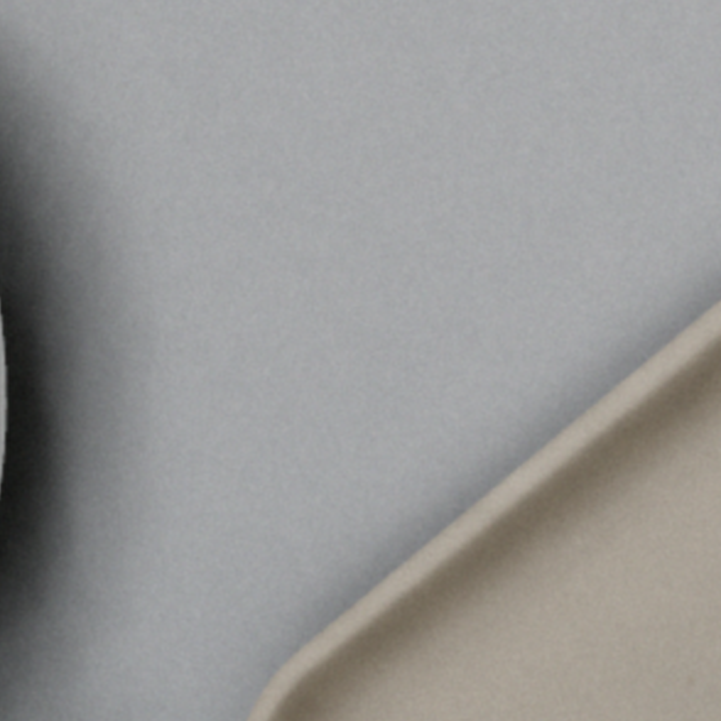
the spot at pixel (87, 354) z distance from camera:
26.0 cm
the spot at pixel (712, 602) / the spot at pixel (128, 557) distance:
11.0 cm
3D distance between the spot at pixel (614, 118) and the spot at pixel (361, 64):
4.4 cm
the spot at pixel (349, 717) depth (from camera):
22.4 cm
the spot at pixel (361, 64)/the spot at pixel (94, 381) farther from lens:
the spot at pixel (94, 381)
closest between the spot at pixel (712, 602) and the spot at pixel (128, 557):
the spot at pixel (712, 602)
estimated 3D distance, the spot at pixel (349, 717) to the spot at pixel (94, 381):
7.8 cm
the spot at pixel (614, 118) depth from viewpoint:
19.8 cm
